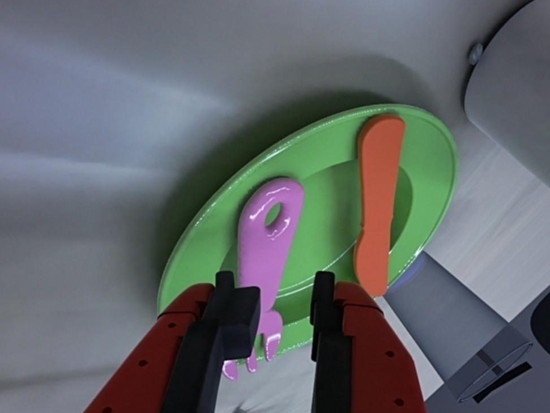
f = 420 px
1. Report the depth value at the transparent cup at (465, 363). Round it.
19 cm
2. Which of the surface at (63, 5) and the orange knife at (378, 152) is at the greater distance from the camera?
the orange knife at (378, 152)
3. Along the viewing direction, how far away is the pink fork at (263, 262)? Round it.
13 cm
